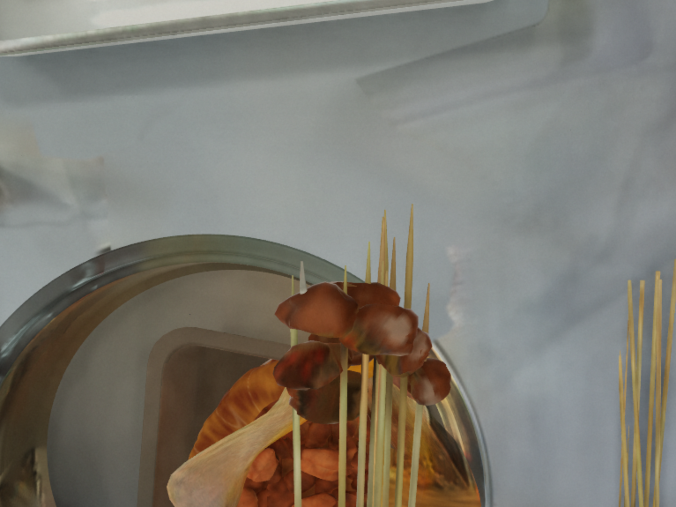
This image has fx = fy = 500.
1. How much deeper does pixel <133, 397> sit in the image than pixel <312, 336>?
23.4 cm farther.
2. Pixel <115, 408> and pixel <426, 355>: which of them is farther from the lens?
Pixel <115, 408> sits farther back.
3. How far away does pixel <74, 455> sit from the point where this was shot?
43.2 cm from the camera.
